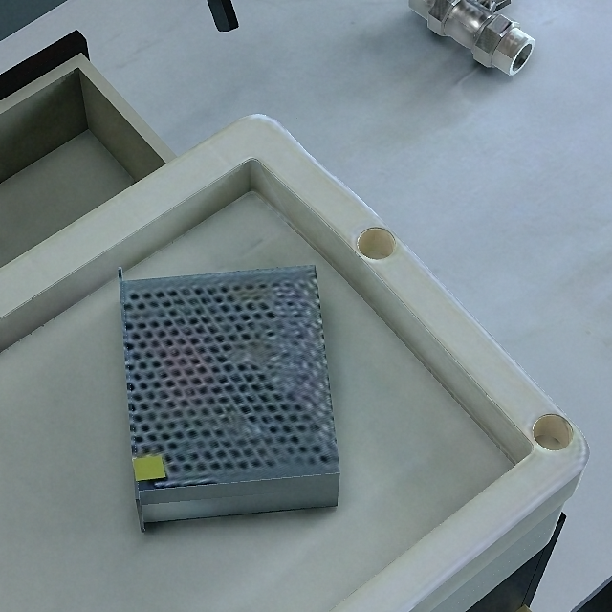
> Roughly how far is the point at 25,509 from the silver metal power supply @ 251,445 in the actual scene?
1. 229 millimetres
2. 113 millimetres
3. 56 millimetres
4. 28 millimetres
2.
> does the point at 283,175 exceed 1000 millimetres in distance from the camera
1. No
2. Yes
1.
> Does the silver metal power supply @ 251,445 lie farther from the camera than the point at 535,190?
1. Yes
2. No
2.
